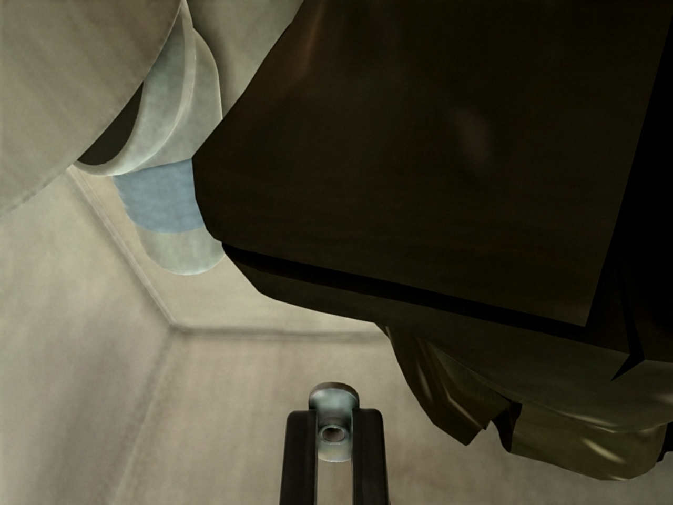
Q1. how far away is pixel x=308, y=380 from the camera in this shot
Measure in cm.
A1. 26.5 cm

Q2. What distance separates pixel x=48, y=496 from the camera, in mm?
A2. 200 mm

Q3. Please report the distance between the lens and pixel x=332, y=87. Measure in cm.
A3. 6.1 cm

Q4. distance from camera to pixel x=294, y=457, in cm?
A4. 9.9 cm

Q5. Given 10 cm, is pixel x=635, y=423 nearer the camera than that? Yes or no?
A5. yes

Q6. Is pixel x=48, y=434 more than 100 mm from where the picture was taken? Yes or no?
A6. yes

